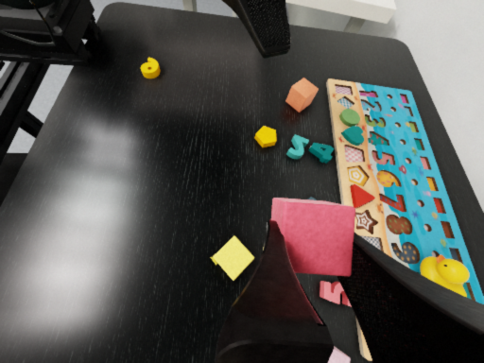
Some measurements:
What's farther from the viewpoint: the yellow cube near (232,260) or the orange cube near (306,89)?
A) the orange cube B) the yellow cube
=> A)
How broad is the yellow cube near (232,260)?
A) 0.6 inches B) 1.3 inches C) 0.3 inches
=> B)
